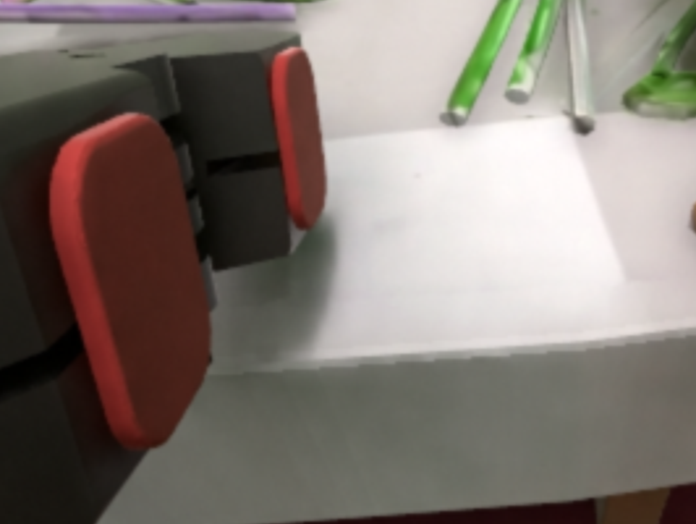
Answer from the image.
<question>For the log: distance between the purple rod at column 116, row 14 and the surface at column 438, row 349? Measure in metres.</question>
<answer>Around 0.165 metres, point to point.</answer>
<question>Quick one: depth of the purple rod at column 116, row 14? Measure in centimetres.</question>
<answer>The purple rod at column 116, row 14 sits about 25.8 centimetres away.</answer>
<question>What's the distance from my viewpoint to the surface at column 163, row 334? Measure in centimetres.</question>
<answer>8.8 centimetres, roughly.</answer>
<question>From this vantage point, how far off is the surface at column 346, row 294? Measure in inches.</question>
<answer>7.0 inches from the camera.</answer>
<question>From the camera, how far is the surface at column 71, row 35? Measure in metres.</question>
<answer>Approximately 0.276 metres.</answer>
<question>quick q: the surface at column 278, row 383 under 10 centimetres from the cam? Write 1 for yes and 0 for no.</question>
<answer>0</answer>
